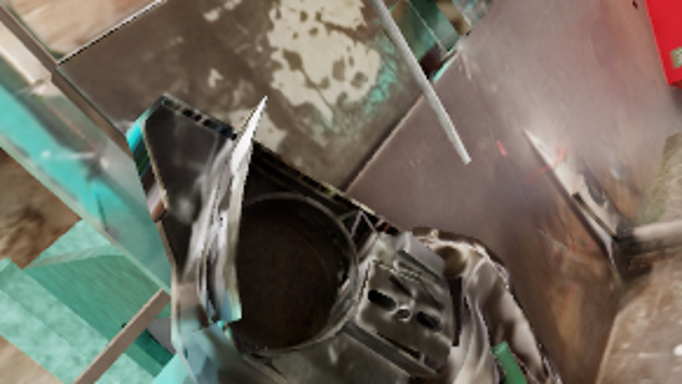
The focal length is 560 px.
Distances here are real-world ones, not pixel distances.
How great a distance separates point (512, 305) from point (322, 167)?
0.165 meters

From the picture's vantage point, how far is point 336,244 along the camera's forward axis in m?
0.319

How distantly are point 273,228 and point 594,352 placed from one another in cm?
32.3

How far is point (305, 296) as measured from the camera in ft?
0.983

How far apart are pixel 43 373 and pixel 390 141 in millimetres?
929

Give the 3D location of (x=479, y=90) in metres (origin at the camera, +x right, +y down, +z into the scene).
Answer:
(0.119, -0.085, 0.461)

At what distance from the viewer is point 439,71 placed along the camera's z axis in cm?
43.8

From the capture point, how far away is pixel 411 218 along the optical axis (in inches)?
14.78

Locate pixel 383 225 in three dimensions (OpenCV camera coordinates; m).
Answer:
(0.028, 0.021, 0.340)

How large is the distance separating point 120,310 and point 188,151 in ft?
2.340

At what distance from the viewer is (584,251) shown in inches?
19.26

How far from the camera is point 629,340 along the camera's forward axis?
0.456 meters

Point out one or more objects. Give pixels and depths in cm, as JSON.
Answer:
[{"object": "black machine cover", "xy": [275, 333], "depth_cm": 28.4}]

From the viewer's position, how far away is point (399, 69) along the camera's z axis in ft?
1.334

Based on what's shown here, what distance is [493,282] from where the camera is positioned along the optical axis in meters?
0.366
